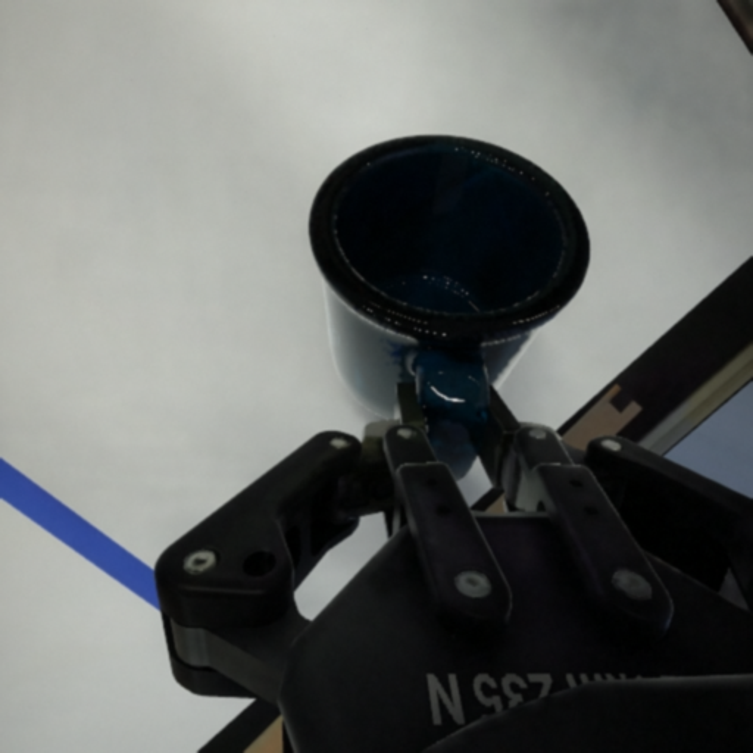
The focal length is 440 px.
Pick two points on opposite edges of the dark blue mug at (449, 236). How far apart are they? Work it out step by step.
Real span ≈ 12.5 cm
Opposite edges: (353, 397), (503, 148)
Span in the image = √((503 - 353)² + (397 - 148)²) = 291 px
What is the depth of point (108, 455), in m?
0.293
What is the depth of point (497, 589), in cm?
6.8
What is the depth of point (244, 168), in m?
0.257
